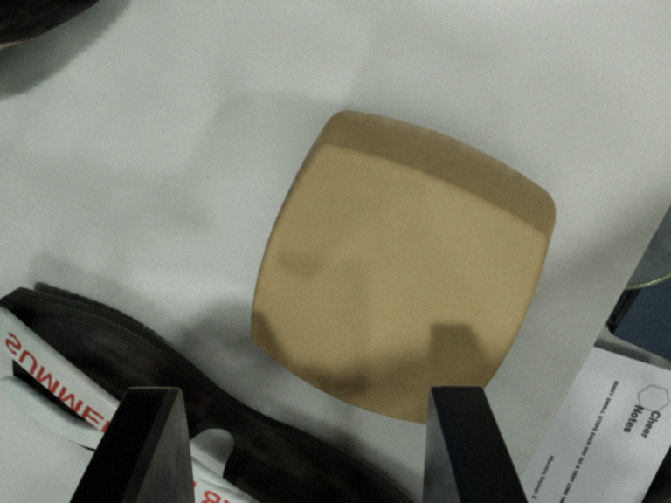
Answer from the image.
Operator: Give the two-axis move, ignoring depth, that centers the gripper on the light tan block. Answer in millimeters.
Robot: right: 21, up: 17
Operator: how much left or right till im lined up with the spot at pixel (269, 65)
Answer in millimeters.
Robot: left: 13
Operator: Is 60 mm more than the distance from the fingertips to the spot at pixel (383, 289)?
Robot: Yes
Operator: How much do the fingers need to go left or right to get in line with the spot at pixel (547, 27)? Answer in millimeters.
Robot: right: 52
Operator: Ignoring left-right and up-down, how far ahead of the fingers along the tool axis is the spot at pixel (269, 65)? Answer in millimeters. Leave out the unit.
Robot: 96
